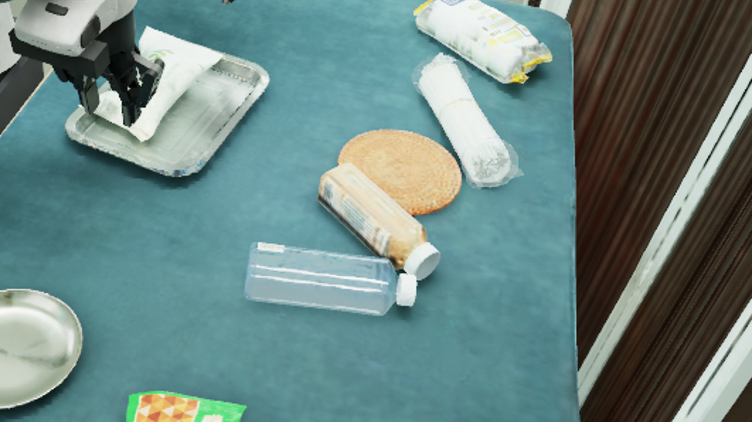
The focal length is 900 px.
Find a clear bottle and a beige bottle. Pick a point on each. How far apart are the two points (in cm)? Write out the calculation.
Clear bottle: at (374, 289), depth ≈ 90.5 cm
Beige bottle: at (385, 232), depth ≈ 97.0 cm
Offset across the image ≈ 5.1 cm
Depth offset = 97.0 − 90.5 = 6.5 cm
Distance = √(offset across the image² + depth offset²) = √(5.1² + 6.5²) = 8.3 cm
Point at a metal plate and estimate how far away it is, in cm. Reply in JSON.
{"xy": [12, 333], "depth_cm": 86.2}
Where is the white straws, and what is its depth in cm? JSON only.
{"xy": [470, 125], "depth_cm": 113.5}
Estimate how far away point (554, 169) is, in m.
1.160
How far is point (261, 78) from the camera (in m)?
1.202
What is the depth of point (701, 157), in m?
1.095
